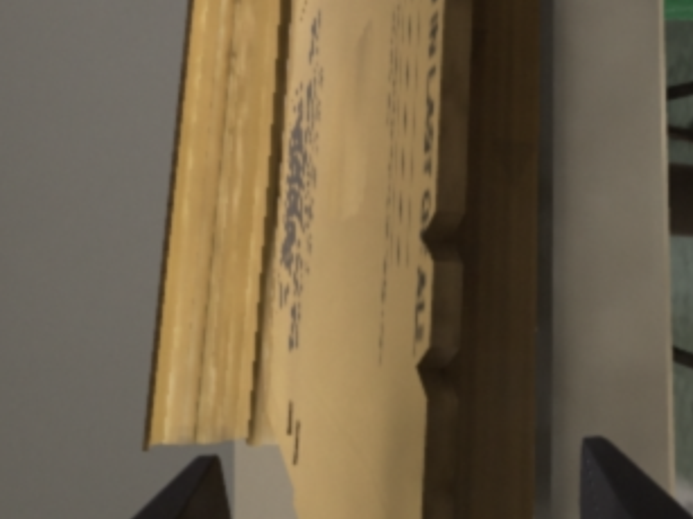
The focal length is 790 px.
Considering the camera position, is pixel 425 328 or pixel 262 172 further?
pixel 262 172

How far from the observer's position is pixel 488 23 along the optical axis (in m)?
0.151

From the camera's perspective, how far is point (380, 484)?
0.137 meters

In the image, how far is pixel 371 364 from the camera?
152 mm

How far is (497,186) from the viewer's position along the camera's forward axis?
0.150 metres

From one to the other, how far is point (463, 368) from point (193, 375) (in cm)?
40.7

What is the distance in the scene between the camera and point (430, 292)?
0.362ft

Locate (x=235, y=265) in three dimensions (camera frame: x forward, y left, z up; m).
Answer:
(0.541, 0.073, -0.002)

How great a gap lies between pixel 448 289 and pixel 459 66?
0.032 meters

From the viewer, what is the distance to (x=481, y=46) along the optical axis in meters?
0.151

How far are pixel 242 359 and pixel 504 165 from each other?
16.10 inches

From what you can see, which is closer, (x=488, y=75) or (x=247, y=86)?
(x=488, y=75)

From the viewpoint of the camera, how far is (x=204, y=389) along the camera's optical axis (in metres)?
0.535

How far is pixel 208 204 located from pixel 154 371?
113mm

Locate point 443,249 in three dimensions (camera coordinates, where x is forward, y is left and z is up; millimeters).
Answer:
(114, -14, 2)

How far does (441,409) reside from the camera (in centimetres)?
10.9

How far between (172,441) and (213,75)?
24.2cm

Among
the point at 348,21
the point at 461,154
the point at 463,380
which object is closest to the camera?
the point at 461,154

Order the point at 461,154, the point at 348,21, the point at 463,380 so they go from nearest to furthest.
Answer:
the point at 461,154
the point at 463,380
the point at 348,21

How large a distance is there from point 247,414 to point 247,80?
0.739ft

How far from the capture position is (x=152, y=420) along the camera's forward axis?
1.739 feet

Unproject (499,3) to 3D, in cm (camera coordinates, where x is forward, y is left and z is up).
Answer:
(15.2, -3.1, 5.1)
